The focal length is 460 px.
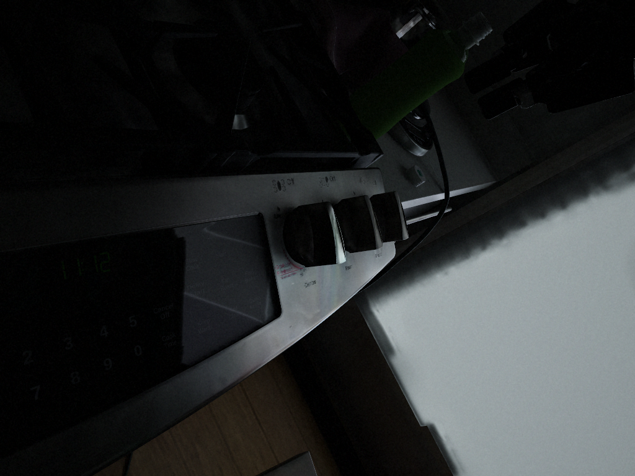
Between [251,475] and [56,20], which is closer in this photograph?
[56,20]

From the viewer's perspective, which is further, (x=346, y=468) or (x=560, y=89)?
(x=346, y=468)

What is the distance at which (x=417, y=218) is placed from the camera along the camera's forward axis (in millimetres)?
848

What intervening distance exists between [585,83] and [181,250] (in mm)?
312

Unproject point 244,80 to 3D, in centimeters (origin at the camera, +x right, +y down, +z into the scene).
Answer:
(-7.4, -15.9, 46.8)

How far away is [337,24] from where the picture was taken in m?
0.634

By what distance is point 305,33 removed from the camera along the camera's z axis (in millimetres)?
581

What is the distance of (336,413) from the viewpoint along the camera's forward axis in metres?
1.571

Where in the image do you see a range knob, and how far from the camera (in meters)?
(319, 241), 0.379 meters

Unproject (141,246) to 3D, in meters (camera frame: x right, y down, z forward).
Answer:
(-0.104, 0.005, 0.272)

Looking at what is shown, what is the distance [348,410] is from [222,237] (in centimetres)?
135.5

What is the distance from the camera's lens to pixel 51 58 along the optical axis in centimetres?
34.9

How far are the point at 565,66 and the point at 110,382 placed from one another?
0.391 metres

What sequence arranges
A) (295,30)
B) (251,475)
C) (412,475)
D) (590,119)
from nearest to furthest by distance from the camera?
(295,30), (590,119), (251,475), (412,475)

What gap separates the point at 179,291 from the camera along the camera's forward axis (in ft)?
0.955

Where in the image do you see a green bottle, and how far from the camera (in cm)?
(438, 56), 51.9 cm

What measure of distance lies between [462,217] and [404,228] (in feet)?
2.557

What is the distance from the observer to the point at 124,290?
0.260 metres

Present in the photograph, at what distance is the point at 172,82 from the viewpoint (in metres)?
0.439
